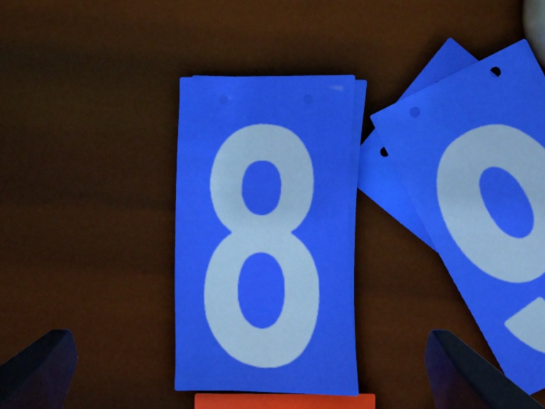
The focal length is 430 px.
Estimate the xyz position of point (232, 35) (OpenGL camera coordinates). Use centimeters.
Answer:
(-1.9, 8.1, -20.6)

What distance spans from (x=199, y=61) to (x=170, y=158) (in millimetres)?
48

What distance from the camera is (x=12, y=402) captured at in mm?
82

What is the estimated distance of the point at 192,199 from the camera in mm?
197

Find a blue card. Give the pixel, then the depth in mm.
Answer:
[268, 236], 194 mm

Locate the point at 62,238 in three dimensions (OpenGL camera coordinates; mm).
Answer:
(-97, -16, -199)

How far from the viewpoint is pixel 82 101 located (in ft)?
0.669

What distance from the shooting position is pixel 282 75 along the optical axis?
0.670 feet

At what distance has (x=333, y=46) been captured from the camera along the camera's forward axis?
0.205 metres

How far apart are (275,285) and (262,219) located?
0.097 feet

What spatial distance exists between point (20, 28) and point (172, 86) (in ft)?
0.257

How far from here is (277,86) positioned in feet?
0.644

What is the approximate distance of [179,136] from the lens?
19.8 cm

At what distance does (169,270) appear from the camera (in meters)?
0.198

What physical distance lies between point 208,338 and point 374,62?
0.485 feet
